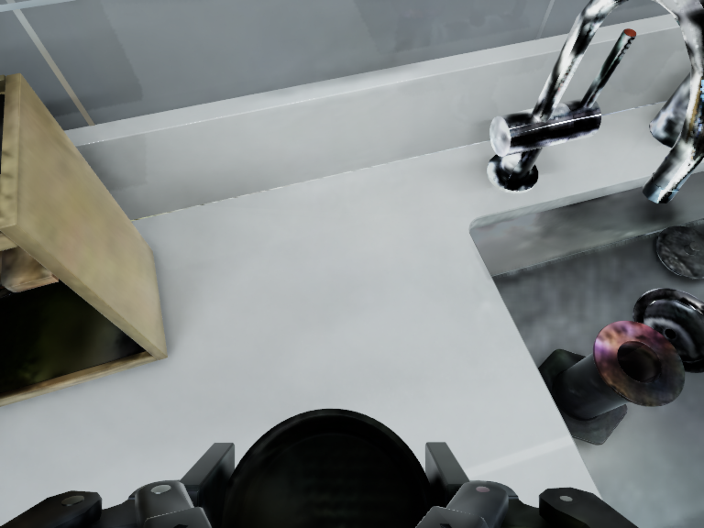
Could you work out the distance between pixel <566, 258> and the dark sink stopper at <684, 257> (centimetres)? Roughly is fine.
Roughly 15 centimetres.
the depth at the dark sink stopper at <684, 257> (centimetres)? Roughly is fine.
61 centimetres from the camera.
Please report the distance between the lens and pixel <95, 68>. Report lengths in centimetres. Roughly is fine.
Roughly 33 centimetres.
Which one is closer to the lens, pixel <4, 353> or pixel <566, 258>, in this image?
Pixel <4, 353> is closer.
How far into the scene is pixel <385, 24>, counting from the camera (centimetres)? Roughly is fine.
The depth is 37 centimetres.
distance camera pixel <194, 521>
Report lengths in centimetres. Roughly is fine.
About 9 centimetres.
